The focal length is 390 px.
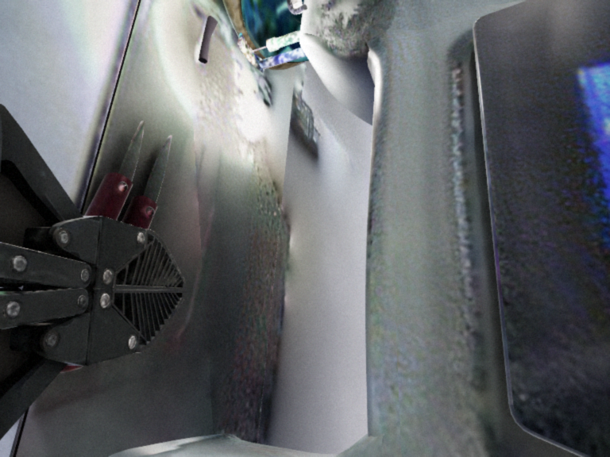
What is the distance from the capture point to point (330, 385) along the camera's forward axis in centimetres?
41.9

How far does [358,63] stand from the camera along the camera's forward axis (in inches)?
8.18

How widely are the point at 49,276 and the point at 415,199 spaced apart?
0.118 meters

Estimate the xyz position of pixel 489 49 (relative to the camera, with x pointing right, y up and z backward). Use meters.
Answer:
(0.067, 0.065, -0.140)

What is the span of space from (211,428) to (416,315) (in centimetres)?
18.3

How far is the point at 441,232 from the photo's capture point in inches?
5.19

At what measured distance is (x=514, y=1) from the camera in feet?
0.506

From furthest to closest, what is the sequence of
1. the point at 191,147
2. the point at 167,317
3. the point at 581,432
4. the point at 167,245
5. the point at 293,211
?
1. the point at 293,211
2. the point at 191,147
3. the point at 167,245
4. the point at 167,317
5. the point at 581,432

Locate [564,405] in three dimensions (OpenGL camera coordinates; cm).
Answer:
(6.2, -4.2, -9.2)

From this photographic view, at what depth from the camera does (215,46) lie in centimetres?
28.0

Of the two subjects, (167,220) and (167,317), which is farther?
(167,220)

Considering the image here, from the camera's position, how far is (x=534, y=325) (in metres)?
0.101

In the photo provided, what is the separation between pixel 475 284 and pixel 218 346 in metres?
0.187

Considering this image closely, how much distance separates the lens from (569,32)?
13.0cm

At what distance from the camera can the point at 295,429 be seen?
13.52 inches

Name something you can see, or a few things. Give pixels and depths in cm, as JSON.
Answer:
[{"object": "red thread snips", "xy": [110, 200], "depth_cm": 17.7}]

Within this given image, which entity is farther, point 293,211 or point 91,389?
point 293,211

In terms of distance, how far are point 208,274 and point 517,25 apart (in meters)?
0.208
